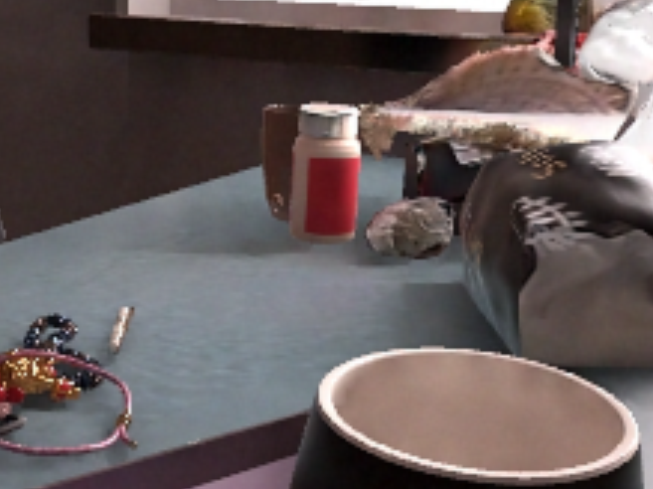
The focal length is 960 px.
What is the depth value of the black soft package located at (x=585, y=296)? Tell me briefly. 0.472 m or so.
What's the depth of the spot at pixel (x=588, y=114) in this frame? Tell me briefly. Approximately 0.721 m.
How much distance separates the camera from the spot at pixel (x=568, y=189)? Tell me briefly. It's about 0.492 m away.
If I'm looking through this camera, how far away is the spot at pixel (x=162, y=1)? Tell me briefly. I'd estimate 1.349 m.
So how far away from us is the spot at pixel (x=186, y=61) in this picture? Tell me briefly. 1.256 m, roughly.
What's the z-distance of the spot at pixel (x=633, y=287) from the camera? Tell me briefly. Looks like 0.473 m.
Camera distance of the spot at pixel (x=81, y=4)? Tell me briefly. Roughly 1.304 m from the viewpoint.
